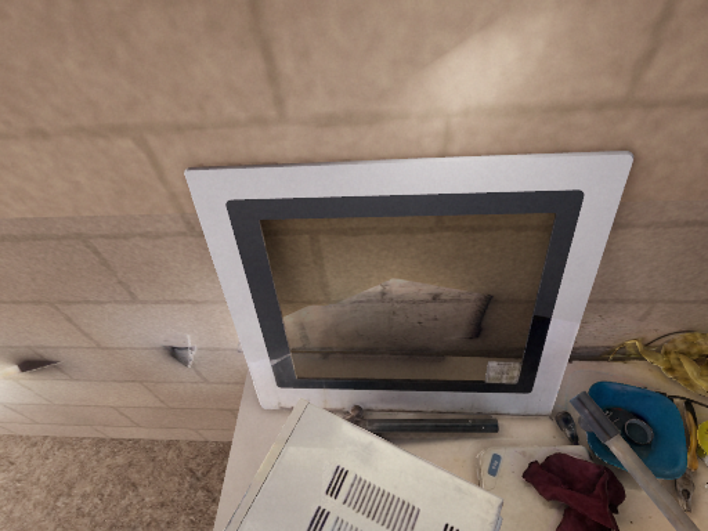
Tell me the distance from the viewpoint to the maroon rag @ (592,506). I need it in centimeters.
70.8 centimeters.

Tell me the distance from the viewpoint to the dark grey rod @ (356,419). I need it in centimeters.
89.0 centimeters.

Tell me the distance from the viewpoint to the yellow handled pliers @ (681,484). I need it in centimeters.
77.8 centimeters.

Tell me the distance from the viewpoint to the surface at (490,512). I need it in centimeters.
56.3 centimeters.

Tell me the distance from the viewpoint to the long grey pipe @ (618,447). I need it in centimeters.
56.1 centimeters.

Tell me the distance from the viewpoint to the surface at (512,112). I need it in centimeters.
52.4 centimeters.

please estimate depth for the white framed glass door @ (430,333)
I need it in centimeters.
77.2 centimeters.

Guess how far the surface at (437,6) is from the lens. I need it in centimeters.
43.8 centimeters.

